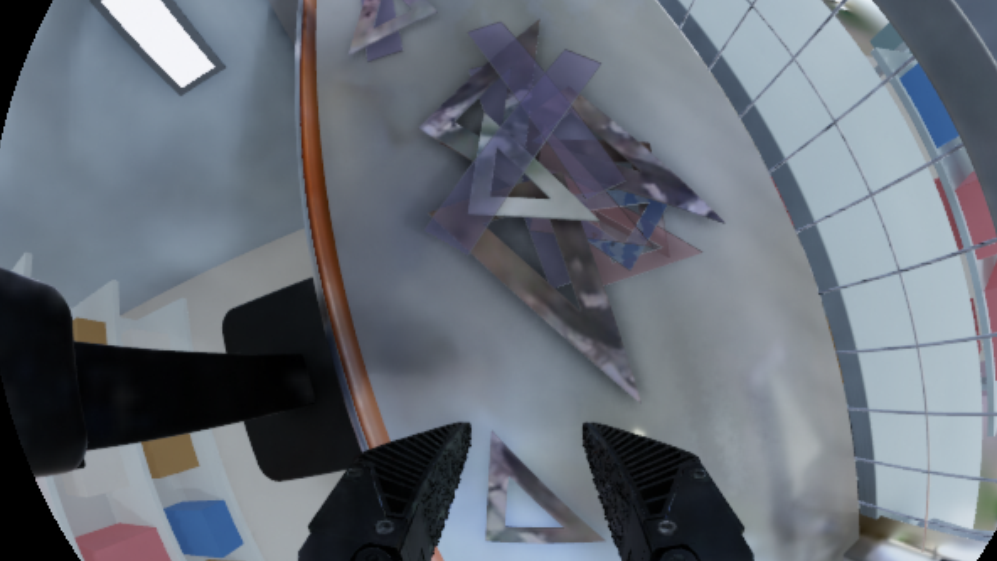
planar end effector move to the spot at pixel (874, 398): 28.8 centimetres right, 4.9 centimetres down
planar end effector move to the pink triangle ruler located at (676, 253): 8.8 centimetres right, 6.9 centimetres up
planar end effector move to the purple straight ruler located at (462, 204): 3.4 centimetres left, 9.6 centimetres up
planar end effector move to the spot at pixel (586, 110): 3.8 centimetres right, 16.0 centimetres up
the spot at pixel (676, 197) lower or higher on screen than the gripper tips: higher
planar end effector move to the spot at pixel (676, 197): 9.0 centimetres right, 10.2 centimetres up
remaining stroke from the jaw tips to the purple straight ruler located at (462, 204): 5.7 centimetres
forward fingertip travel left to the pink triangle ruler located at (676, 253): 7.1 centimetres
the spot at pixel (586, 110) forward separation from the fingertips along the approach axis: 9.4 centimetres
